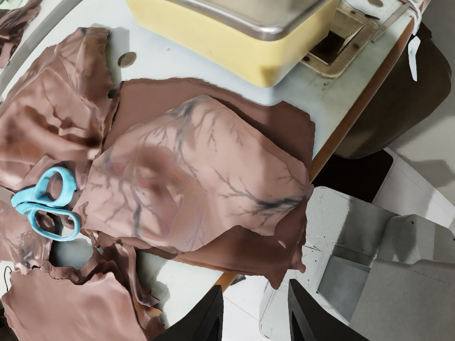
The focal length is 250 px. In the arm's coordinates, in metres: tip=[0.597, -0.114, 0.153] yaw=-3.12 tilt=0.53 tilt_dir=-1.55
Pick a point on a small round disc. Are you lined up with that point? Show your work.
Small round disc: at (131, 57)
Going straight down, the gripper lands at: (257, 266)
Offset right in the picture ≈ -0.142 m
Offset up in the picture ≈ 0.227 m
Picture right, in the arm's axes = (cos(yaw), sin(yaw)) = (cos(-3.12), sin(-3.12)) = (-1.000, -0.022)
Picture up, in the arm's axes = (-sin(yaw), cos(yaw)) = (0.022, -1.000)
Move = offset right * picture right + offset up * picture up = -0.142 * (-1.000, -0.022) + 0.227 * (0.022, -1.000) = (0.147, -0.224) m
New position = tip + move = (0.597, -0.114) + (0.147, -0.224) = (0.744, -0.338) m
Length of the move = sqrt(0.147^2 + (-0.224)^2) = 0.268 m
Lined up (within 0.02 m)? 0.268 >= 0.02, so no
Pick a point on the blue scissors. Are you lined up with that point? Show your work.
Blue scissors: at (24, 196)
Going straight down, the gripper lands at: (257, 266)
Offset right in the picture ≈ -0.247 m
Offset up in the picture ≈ 0.059 m
Picture right, in the arm's axes = (cos(yaw), sin(yaw)) = (cos(-3.12), sin(-3.12)) = (-1.000, -0.022)
Picture up, in the arm's axes = (-sin(yaw), cos(yaw)) = (0.022, -1.000)
Move = offset right * picture right + offset up * picture up = -0.247 * (-1.000, -0.022) + 0.059 * (0.022, -1.000) = (0.248, -0.054) m
New position = tip + move = (0.597, -0.114) + (0.248, -0.054) = (0.845, -0.168) m
Length of the move = sqrt(0.248^2 + (-0.054)^2) = 0.254 m
Lined up (within 0.02 m)? 0.254 >= 0.02, so no
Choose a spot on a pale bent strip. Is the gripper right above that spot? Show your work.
Pale bent strip: at (412, 48)
Going straight down, the gripper lands at: (257, 266)
Offset right in the picture ≈ 0.229 m
Offset up in the picture ≈ 0.263 m
Picture right, in the arm's axes = (cos(yaw), sin(yaw)) = (cos(-3.12), sin(-3.12)) = (-1.000, -0.022)
Picture up, in the arm's axes = (-sin(yaw), cos(yaw)) = (0.022, -1.000)
Move = offset right * picture right + offset up * picture up = 0.229 * (-1.000, -0.022) + 0.263 * (0.022, -1.000) = (-0.223, -0.268) m
New position = tip + move = (0.597, -0.114) + (-0.223, -0.268) = (0.374, -0.382) m
Length of the move = sqrt((-0.223)^2 + (-0.268)^2) = 0.349 m
Lined up (within 0.02 m)? 0.349 >= 0.02, so no
